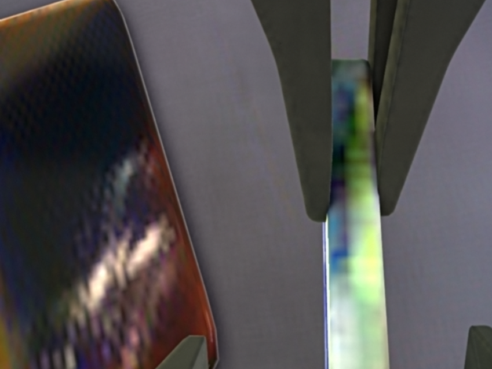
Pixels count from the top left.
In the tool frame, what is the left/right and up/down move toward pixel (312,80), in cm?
It's 0.4cm left and 4.4cm up in the gripper's frame.
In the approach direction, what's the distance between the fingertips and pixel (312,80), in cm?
Looks like 0.9cm.
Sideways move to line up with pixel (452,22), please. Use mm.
About 16mm right, I think.
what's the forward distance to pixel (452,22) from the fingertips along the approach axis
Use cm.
Around 1.0cm forward.
